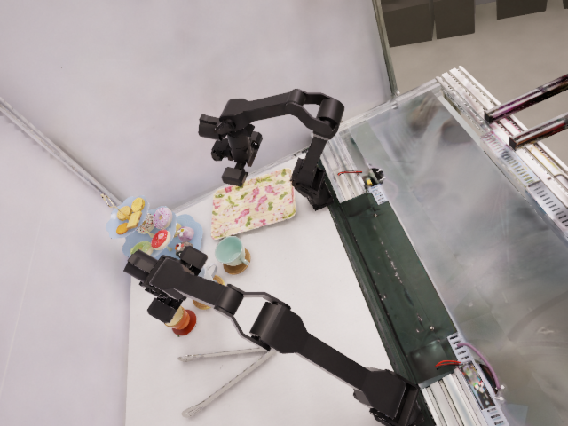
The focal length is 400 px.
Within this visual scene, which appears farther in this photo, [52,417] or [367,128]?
[367,128]

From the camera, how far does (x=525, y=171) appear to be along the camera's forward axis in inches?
40.37

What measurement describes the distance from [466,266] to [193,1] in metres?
0.949

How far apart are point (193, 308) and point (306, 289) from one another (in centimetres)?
35.0

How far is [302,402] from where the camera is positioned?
35.84 inches

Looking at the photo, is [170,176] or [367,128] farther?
[170,176]

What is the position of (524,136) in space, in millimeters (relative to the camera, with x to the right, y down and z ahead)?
(640, -205, 1065)

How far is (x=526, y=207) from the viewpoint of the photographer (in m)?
0.974

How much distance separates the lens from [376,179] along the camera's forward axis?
1.257 meters

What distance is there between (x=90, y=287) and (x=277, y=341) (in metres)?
0.754

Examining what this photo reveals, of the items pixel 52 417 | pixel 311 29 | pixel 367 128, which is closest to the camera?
pixel 52 417

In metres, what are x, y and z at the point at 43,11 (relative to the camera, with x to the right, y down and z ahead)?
(-0.583, -0.490, 0.969)

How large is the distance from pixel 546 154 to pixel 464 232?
31.4cm

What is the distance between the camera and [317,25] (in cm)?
114.3

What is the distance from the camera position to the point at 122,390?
3.667 feet

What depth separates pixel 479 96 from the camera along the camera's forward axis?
122.8 cm

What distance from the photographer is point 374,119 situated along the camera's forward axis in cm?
134.2
